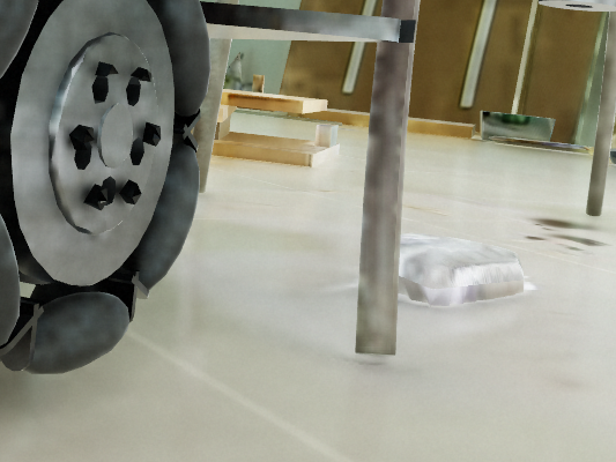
Give an estimate of the distance between the silvery wrapper at [458, 272] and the light brown wooden board at [227, 143].
80.2 centimeters.

Say the depth of the light brown wooden board at [227, 143].
127.2 centimeters.

how far away is the point at [143, 213] from the camera in this shot
30.5 centimeters.

What's the camera depth reading for the silvery wrapper at [458, 272]?
50.5 centimeters.

what is distance of the point at [56, 314] to the camera
26.9 centimeters.

camera to the point at [69, 138] distance pls
25.2 centimeters.

Is it the case that the point at [158, 276] is closer to the camera than the point at [220, 57]?
Yes.

How far is the point at [66, 113] away from the point at [158, 276]?
8.6 centimeters.

